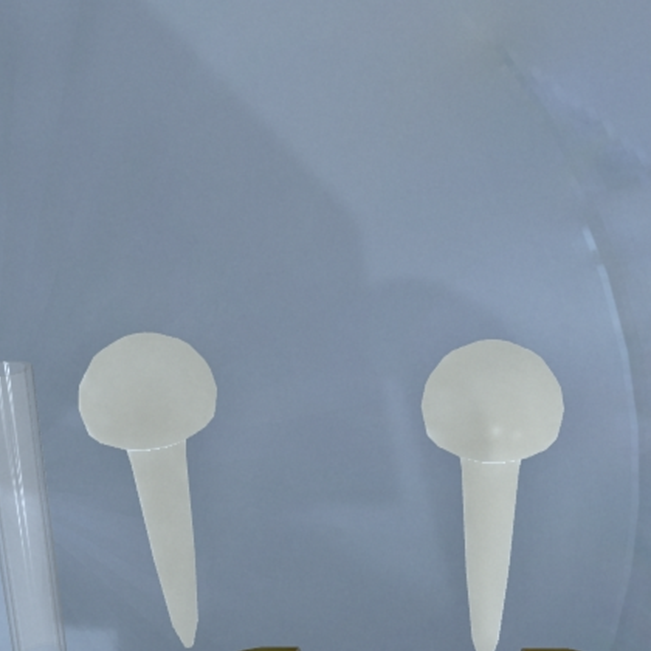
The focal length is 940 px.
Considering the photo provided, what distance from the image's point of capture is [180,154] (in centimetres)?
11.1

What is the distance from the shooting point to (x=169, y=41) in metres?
0.11

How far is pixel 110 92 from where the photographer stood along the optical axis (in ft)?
0.36

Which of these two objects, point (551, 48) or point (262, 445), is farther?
point (262, 445)

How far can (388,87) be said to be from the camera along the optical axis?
0.10 m

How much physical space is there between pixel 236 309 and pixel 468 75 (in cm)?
3.8

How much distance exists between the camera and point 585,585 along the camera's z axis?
11.6 cm

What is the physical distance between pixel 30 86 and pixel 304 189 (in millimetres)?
34

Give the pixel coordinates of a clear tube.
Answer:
(0,392)

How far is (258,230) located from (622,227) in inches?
1.64

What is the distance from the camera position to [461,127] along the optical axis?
0.10m

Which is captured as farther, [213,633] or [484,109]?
[213,633]

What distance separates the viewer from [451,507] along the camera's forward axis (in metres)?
0.12

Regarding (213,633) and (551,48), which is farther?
(213,633)

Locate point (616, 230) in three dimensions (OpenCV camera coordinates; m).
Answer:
(0.032, -0.010, 0.102)

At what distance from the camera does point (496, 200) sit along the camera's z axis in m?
0.11

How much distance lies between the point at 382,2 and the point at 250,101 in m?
0.02

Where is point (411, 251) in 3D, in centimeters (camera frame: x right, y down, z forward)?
(1.0, -0.9, 11.0)
